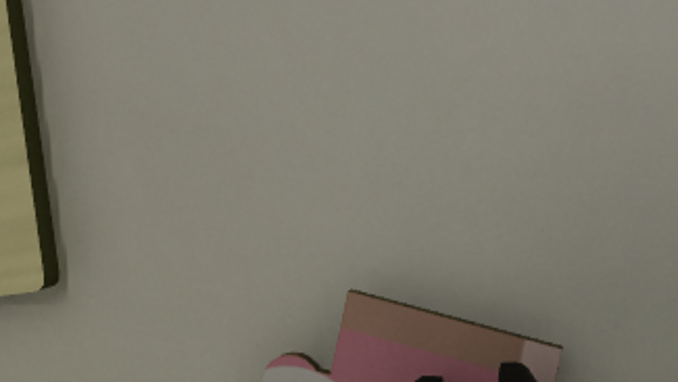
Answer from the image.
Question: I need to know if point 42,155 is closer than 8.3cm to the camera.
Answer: No.

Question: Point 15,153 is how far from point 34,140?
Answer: Approx. 0.3cm.

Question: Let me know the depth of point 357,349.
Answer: Approx. 12.3cm.

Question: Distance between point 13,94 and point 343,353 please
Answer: Approx. 6.0cm.

